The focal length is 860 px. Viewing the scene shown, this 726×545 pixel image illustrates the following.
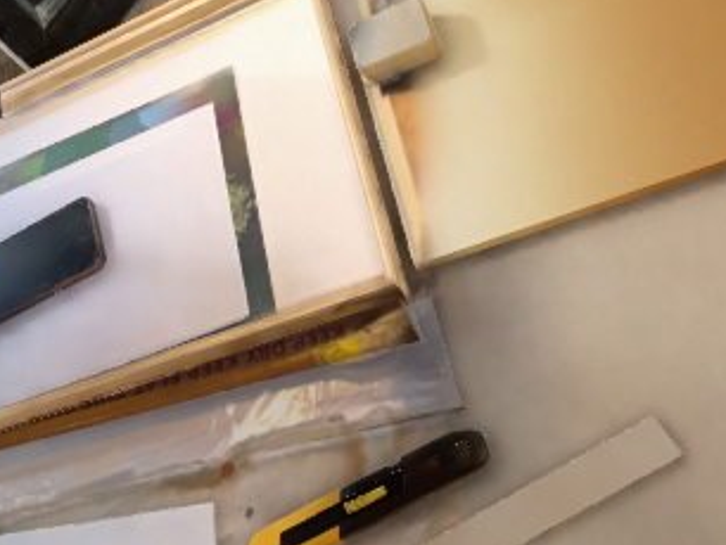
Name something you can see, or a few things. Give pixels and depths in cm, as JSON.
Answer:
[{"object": "orange-tan board", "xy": [525, 124], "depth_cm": 58.8}, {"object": "clear plastic sheet", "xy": [32, 467], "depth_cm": 60.9}, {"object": "white paper sheet", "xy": [164, 207], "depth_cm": 65.2}]

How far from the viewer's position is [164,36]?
2.418 feet

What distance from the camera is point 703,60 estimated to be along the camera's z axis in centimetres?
56.5

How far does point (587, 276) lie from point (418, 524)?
6.95 inches

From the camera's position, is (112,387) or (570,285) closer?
(570,285)

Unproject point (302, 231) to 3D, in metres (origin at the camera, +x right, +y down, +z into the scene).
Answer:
(-0.044, -0.030, 0.604)

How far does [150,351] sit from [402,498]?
20.7cm

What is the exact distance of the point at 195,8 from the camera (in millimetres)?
718

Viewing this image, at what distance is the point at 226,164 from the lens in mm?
650

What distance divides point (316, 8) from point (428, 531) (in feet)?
1.295

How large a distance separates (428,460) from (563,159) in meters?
0.207

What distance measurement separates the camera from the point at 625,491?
48.9 centimetres

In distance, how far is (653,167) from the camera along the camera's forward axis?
54.7 centimetres

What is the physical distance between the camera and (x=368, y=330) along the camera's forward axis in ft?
1.843

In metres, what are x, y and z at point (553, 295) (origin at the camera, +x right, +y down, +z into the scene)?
(0.110, 0.012, 0.545)

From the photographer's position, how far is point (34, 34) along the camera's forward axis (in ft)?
6.308
